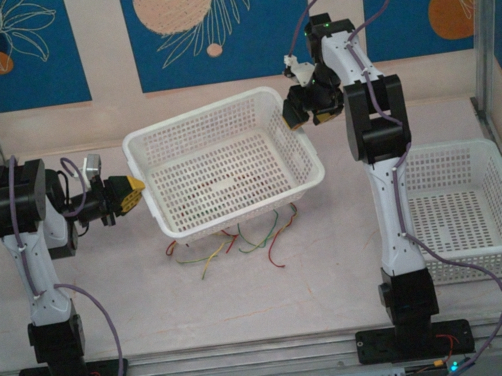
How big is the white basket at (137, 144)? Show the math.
Real span ≈ 35.5 cm
Opposite edges: (141, 195), (303, 130)
Span in the image = √((303 − 141)² + (195 − 130)²) = 175 px
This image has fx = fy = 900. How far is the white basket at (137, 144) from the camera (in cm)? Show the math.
Distance from the camera = focal length × real span ÷ span in the image = 900 × 35.5 ÷ 175 = 182.6 cm
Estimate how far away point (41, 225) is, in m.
1.438
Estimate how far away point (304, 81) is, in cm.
175.1
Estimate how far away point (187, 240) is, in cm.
177.8
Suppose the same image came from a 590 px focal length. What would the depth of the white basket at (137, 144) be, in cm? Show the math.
Distance from the camera = focal length × real span ÷ span in the image = 590 × 35.5 ÷ 175 = 119.7 cm
